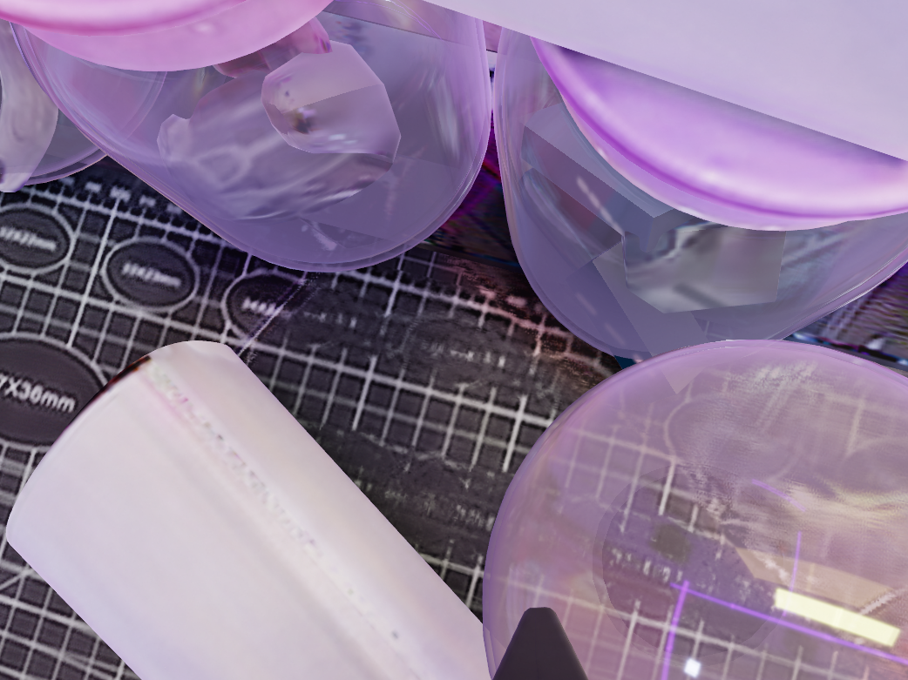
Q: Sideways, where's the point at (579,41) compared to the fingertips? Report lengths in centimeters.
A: 0.4 right
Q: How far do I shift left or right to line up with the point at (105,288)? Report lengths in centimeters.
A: 14.3 left
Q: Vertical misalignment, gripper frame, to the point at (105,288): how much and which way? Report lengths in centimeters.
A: 2.7 up
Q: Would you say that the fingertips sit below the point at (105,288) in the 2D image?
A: yes
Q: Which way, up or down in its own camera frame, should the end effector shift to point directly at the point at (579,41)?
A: up
